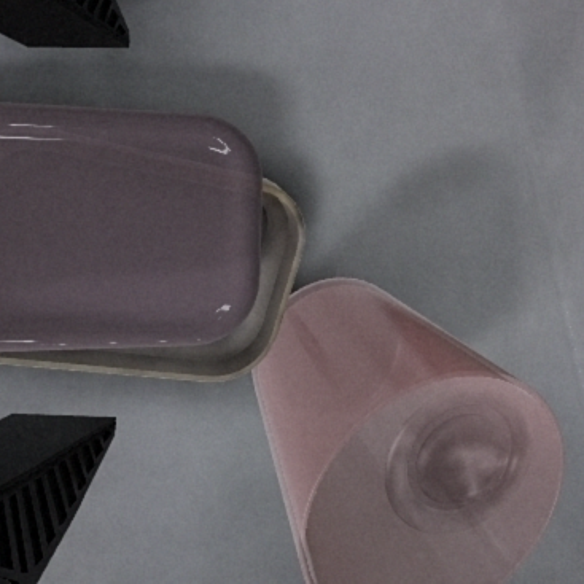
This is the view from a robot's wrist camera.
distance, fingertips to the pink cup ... 0.13 m
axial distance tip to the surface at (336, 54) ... 0.05 m
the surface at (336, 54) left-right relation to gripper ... right
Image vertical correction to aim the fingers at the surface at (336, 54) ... up
